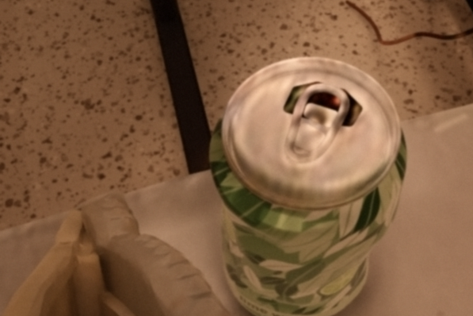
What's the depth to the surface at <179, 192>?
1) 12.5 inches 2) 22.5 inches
1)
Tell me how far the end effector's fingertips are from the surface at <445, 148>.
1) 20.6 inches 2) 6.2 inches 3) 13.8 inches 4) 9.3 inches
2)
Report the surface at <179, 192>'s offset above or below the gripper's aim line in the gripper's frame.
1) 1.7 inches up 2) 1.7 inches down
2)
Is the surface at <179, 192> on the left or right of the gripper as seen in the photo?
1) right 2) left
2)
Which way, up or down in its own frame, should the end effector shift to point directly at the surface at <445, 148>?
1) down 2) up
1)
